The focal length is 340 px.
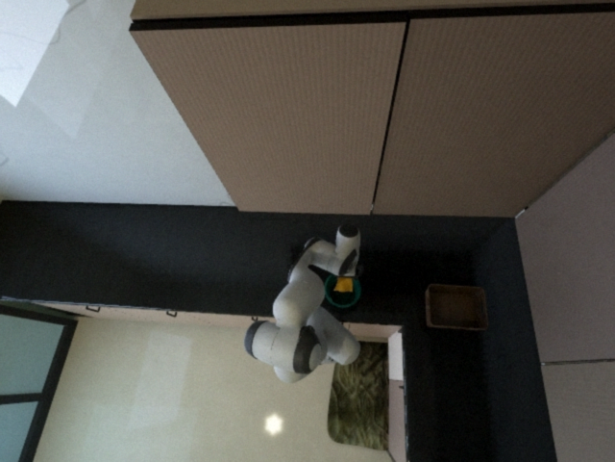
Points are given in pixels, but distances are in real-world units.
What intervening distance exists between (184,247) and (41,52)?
1.002 m

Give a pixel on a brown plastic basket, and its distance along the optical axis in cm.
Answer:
(448, 299), 155.8 cm

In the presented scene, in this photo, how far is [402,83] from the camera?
620 millimetres

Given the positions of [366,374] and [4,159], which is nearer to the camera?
[4,159]

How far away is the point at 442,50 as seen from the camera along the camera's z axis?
55.4 cm

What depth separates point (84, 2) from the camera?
2.766 feet

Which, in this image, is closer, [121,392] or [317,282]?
[317,282]

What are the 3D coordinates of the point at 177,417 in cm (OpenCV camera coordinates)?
(-86.2, 123.1, 224.9)

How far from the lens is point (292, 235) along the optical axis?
1.751 meters

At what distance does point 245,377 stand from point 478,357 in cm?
150.3

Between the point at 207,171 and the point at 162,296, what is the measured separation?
0.665 m

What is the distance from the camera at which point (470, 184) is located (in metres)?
0.920

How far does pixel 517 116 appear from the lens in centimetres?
67.9

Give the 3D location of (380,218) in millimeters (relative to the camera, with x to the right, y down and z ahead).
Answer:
(373, -67, 1747)

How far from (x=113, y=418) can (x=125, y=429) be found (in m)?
0.116

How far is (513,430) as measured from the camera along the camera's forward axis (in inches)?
52.88

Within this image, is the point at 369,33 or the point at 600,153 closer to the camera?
the point at 369,33

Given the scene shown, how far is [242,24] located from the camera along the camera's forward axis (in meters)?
0.540
